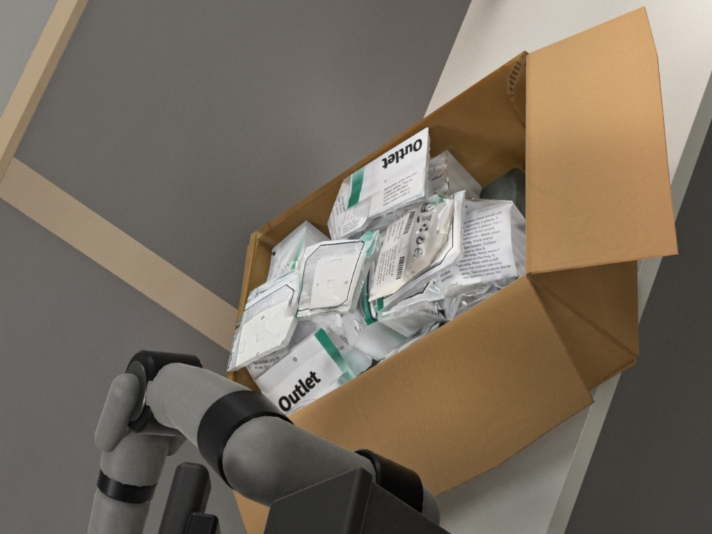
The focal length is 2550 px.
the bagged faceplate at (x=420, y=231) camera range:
3.0 m
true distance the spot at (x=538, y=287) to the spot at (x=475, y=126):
0.4 m
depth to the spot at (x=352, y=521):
2.3 m
